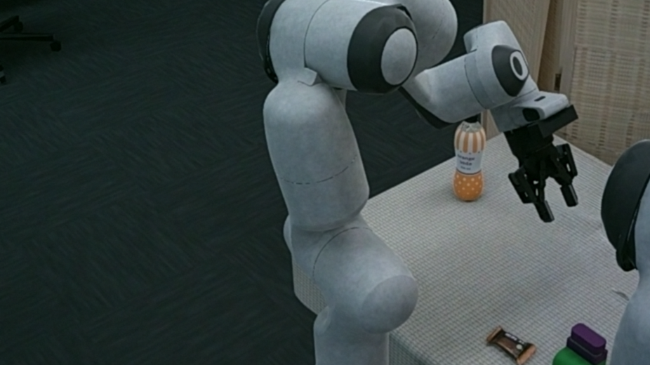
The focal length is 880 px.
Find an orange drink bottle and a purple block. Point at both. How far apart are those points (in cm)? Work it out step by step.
Orange drink bottle: at (472, 152), depth ≈ 185.8 cm
Purple block: at (591, 342), depth ≈ 144.9 cm
Offset across the image ≈ 33.8 cm
Depth offset = 185.8 − 144.9 = 40.9 cm
Straight-line distance = √(offset across the image² + depth offset²) = √(33.8² + 40.9²) = 53.1 cm
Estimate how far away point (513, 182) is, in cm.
147.1
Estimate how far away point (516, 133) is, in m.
1.467
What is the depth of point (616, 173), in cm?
77.1
